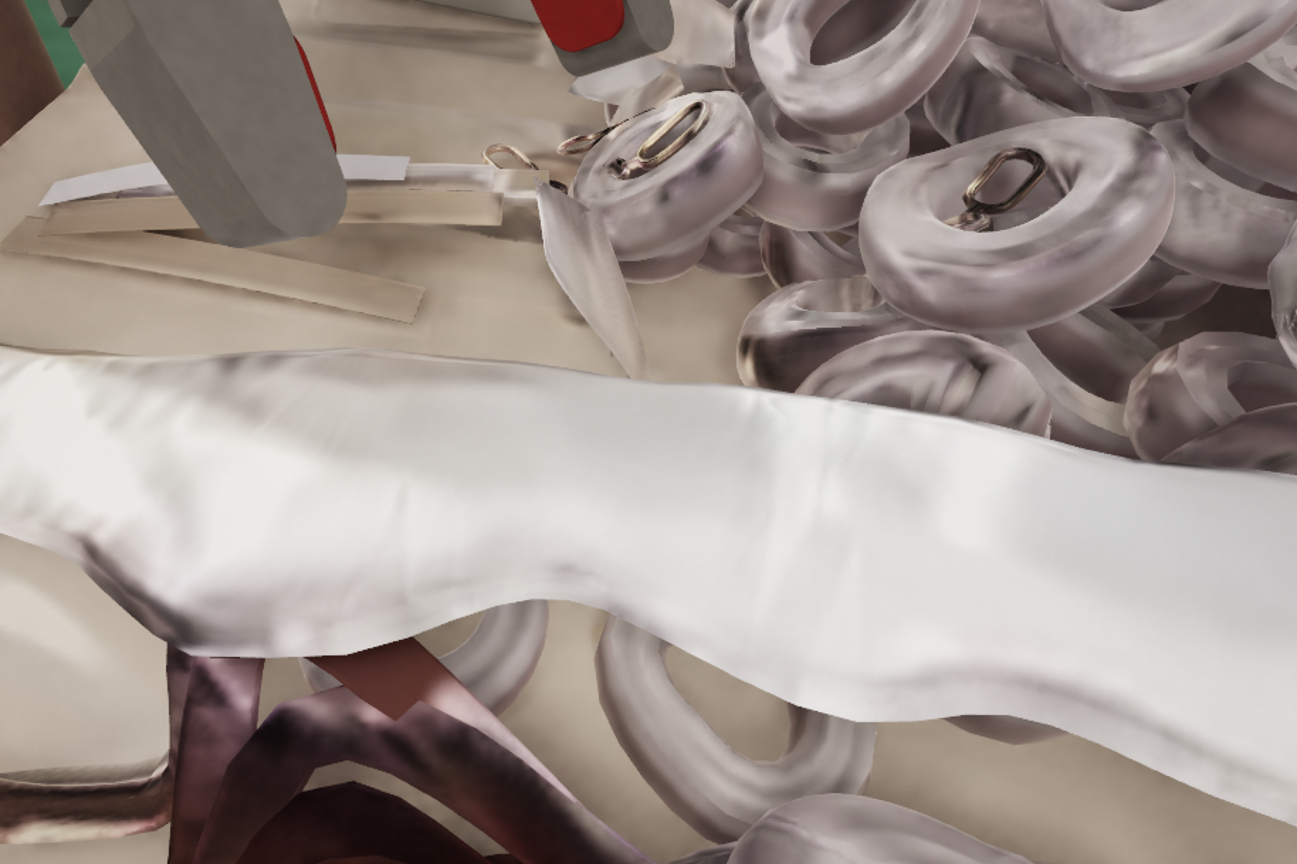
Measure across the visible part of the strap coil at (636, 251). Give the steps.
True size ≈ 10.5 cm
Endpoints: (567, 293), (763, 177)
Size in the image = √((763 - 567)² + (293 - 177)²) = 228 px
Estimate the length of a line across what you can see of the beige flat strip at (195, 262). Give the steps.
True size ≈ 19.8 cm
Endpoints: (12, 229), (419, 303)
Size in the image = √((419 - 12)² + (303 - 229)²) = 414 px
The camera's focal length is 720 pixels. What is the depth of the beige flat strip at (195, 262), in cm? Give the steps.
Depth = focal length × true size / size in the image = 720 × 19.8 / 414 = 34.4 cm
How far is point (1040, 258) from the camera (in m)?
0.212
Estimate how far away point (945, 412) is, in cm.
21.1
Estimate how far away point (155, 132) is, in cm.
14.2
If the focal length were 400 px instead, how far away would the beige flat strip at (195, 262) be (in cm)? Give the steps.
Depth = focal length × true size / size in the image = 400 × 19.8 / 414 = 19.1 cm
